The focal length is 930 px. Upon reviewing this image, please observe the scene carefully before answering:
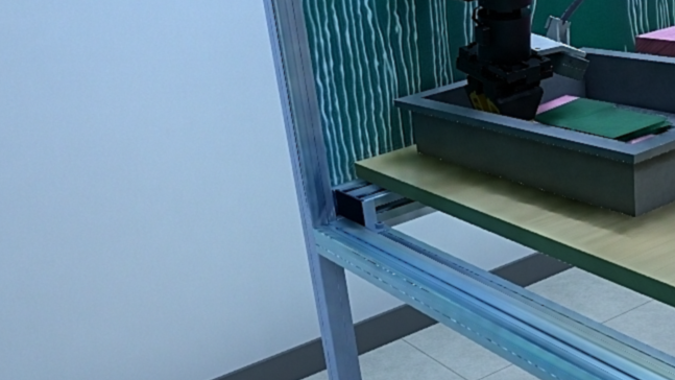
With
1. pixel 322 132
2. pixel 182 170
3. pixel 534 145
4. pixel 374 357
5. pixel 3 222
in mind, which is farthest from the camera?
pixel 374 357

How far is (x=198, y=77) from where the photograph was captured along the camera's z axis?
6.155 ft

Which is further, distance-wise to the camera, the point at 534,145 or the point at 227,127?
the point at 227,127

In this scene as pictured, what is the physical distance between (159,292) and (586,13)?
1.100 m

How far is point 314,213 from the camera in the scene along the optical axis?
1018 millimetres

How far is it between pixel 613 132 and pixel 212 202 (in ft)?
3.743

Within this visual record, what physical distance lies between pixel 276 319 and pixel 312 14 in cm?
117.8

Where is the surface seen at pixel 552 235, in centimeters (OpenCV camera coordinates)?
(18.2, 3.8, 77.7)

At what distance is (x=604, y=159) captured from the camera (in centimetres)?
80.0

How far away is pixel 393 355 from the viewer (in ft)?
7.108

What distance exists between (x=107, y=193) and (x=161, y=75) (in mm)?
249

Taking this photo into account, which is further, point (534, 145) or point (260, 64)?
point (260, 64)

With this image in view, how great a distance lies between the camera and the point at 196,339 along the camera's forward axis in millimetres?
1992

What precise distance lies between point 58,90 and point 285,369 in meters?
0.781

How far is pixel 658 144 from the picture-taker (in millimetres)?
764

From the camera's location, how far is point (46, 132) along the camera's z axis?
1760 millimetres

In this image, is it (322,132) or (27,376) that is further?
(27,376)

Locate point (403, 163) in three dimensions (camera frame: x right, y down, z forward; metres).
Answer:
(0.073, -0.029, 1.035)

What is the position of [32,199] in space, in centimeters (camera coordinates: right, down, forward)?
(-56.1, 2.0, 177.3)

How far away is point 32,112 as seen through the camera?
174.1cm

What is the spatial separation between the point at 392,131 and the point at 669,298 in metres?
0.480

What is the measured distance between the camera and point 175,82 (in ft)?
6.090

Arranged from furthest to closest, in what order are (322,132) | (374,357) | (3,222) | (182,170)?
(374,357)
(182,170)
(3,222)
(322,132)
